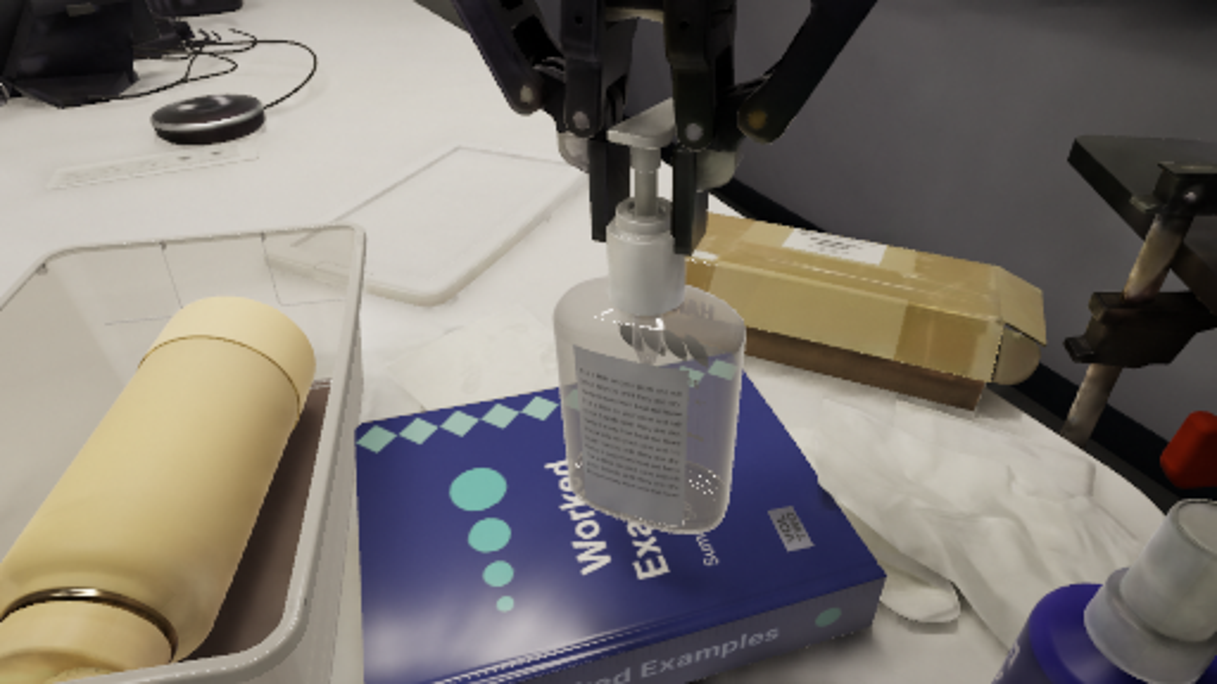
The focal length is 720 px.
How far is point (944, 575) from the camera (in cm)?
37.7
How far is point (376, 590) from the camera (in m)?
0.334
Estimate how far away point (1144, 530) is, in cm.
41.6
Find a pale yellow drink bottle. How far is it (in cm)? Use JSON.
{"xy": [210, 390], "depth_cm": 38.5}
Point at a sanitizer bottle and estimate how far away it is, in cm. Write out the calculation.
Position in the image: (633, 414)
Edge pixels: (554, 329), (733, 310)
Apparent size = sqrt((733 - 554)^2 + (329 - 310)^2) = 180 px
Physical size ≈ 6.6 cm
Distance = focal length * physical size / apparent size = 720 * 6.6 / 180 = 26.4 cm
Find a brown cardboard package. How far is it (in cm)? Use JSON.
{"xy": [890, 336], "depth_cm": 49.6}
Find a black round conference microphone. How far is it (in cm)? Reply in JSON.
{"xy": [215, 124], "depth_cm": 91.9}
